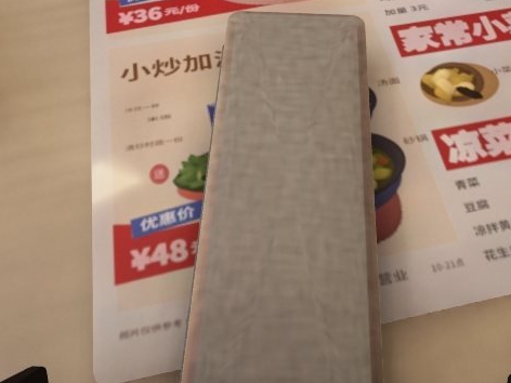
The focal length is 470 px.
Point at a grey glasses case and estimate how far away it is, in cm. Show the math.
Location: (276, 147)
Edges: (201, 211), (374, 211)
Span in pixels = 374 − 201 = 173 px
Actual span ≈ 5.7 cm
Depth = focal length × actual span ÷ span in pixels = 470 × 5.7 ÷ 173 = 15.5 cm
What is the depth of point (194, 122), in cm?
20.1
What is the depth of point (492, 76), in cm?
21.6
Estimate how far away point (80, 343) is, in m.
0.160
